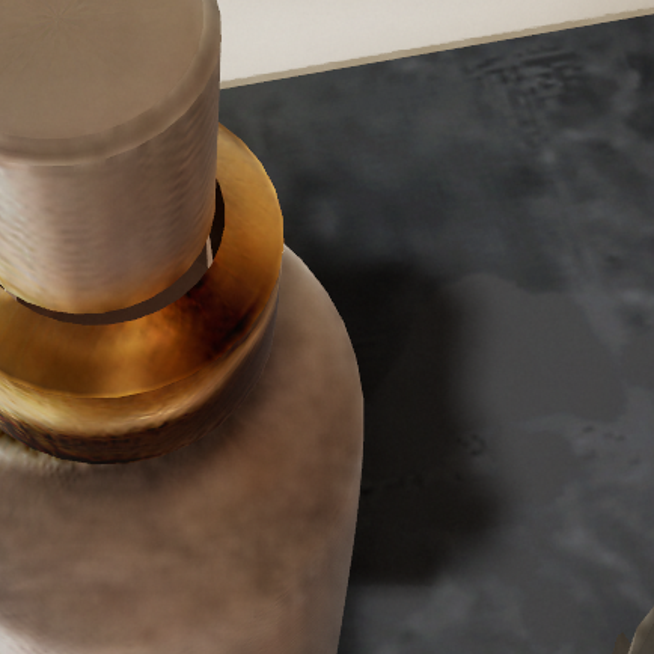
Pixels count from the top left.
Find the depth of pixel (x=56, y=496). around 102 millimetres
Say how far pixel (x=124, y=556) is from pixel (x=281, y=475). around 11 millimetres
please estimate depth for pixel (x=32, y=394) around 90 millimetres
Give me the direct distance from pixel (x=24, y=55) to pixel (x=56, y=496). around 34 millimetres
distance camera pixel (x=220, y=522) around 104 millimetres
